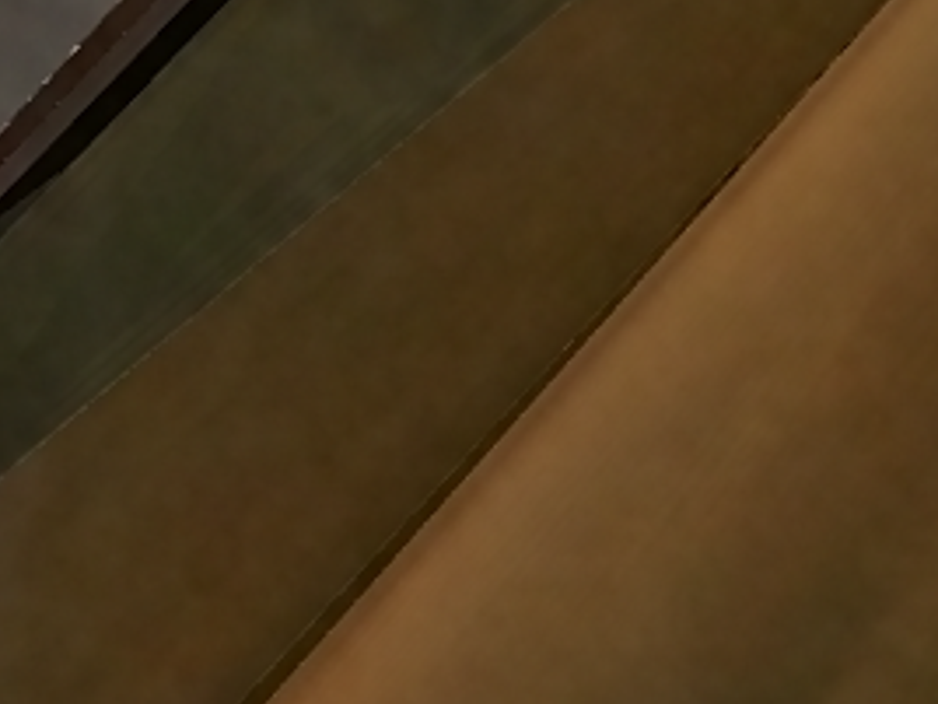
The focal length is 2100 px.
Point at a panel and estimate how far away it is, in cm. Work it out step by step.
Location: (103, 281)
Edge pixels: (92, 144), (219, 297)
Span in pixels = sqrt((219 - 92)^2 + (297 - 144)^2) = 199 px
Real span: about 1.9 cm
Depth = focal length * real span / span in pixels = 2100 * 1.9 / 199 = 20.1 cm
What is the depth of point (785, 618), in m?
0.280
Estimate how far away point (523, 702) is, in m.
0.330
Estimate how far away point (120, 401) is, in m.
0.445
